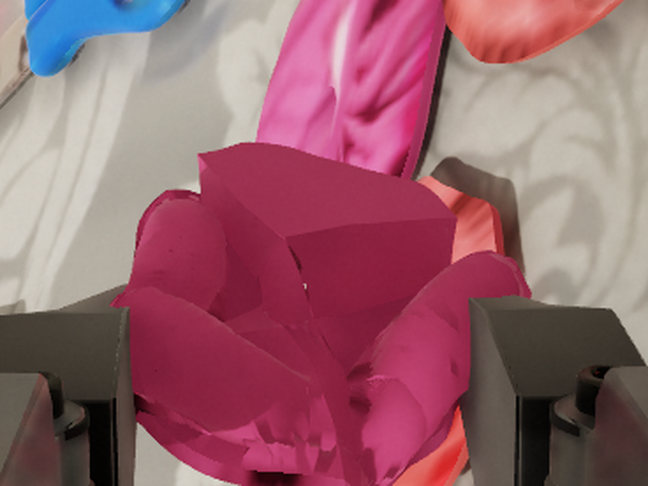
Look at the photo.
So which is further, the magenta fabric rosette at pixel <354, 340> or the spot at pixel <430, 92>? -> the spot at pixel <430, 92>
How far into the scene is the spot at pixel <94, 432>, counting from the camera? -> 18 cm
Could you tell me how far apart the spot at pixel <430, 92> and the magenta fabric rosette at pixel <354, 340> really are? -> 9 cm
The spot at pixel <397, 356> or the spot at pixel <353, 138>: which one is nearer the camera? -> the spot at pixel <397, 356>
Give the depth of the spot at pixel <418, 289> relative to the camera. -> 23 cm
The spot at pixel <94, 432> is how far from the spot at pixel <335, 379>? -> 4 cm
What distance is the spot at pixel <335, 379> from the camera at? -> 22 cm
Please report the distance between the lens and the spot at pixel <282, 256>. -> 22 cm
